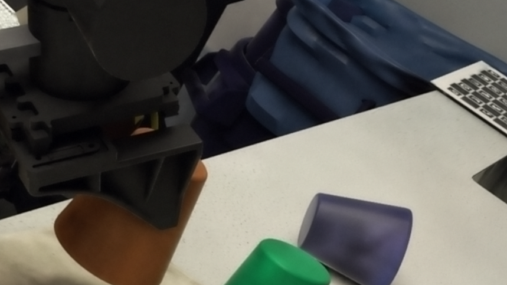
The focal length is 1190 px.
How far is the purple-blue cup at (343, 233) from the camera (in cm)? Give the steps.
Actual span ≈ 9.4 cm
Endpoints: (302, 220), (404, 254)
Apparent span = √((404 − 302)² + (254 − 220)²) = 108 px
Depth = focal length × actual span / apparent span = 1190 × 9.4 / 108 = 103.6 cm
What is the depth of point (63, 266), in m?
0.802
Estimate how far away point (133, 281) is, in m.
0.726
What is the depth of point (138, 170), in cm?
67.2
